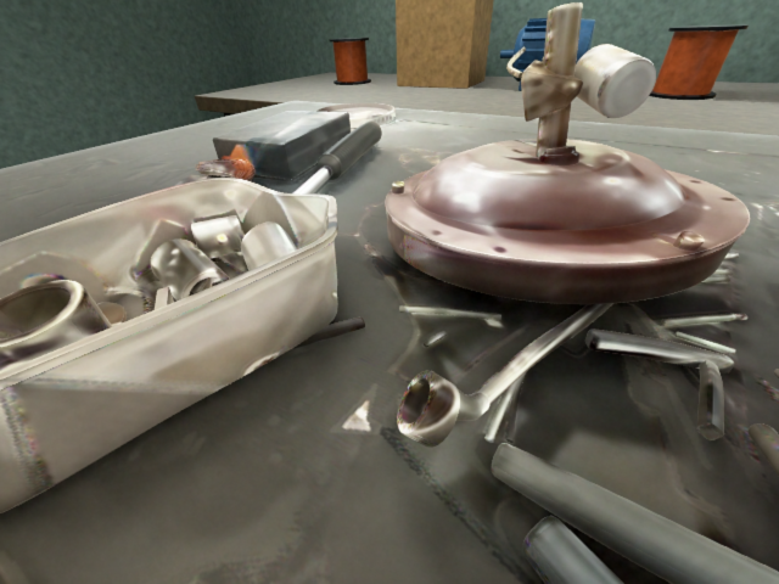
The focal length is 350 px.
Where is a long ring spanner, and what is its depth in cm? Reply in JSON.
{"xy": [416, 415], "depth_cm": 11.9}
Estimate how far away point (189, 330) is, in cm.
12.9
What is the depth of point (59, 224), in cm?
17.6
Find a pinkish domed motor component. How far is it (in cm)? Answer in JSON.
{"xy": [510, 241], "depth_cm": 16.7}
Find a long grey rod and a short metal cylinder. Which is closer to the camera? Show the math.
Long grey rod: at (517, 466), depth ≈ 11.3 cm
Short metal cylinder: at (209, 232), depth ≈ 21.1 cm
Comparison: 11.3 < 21.1
Answer: long grey rod
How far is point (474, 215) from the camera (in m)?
0.189
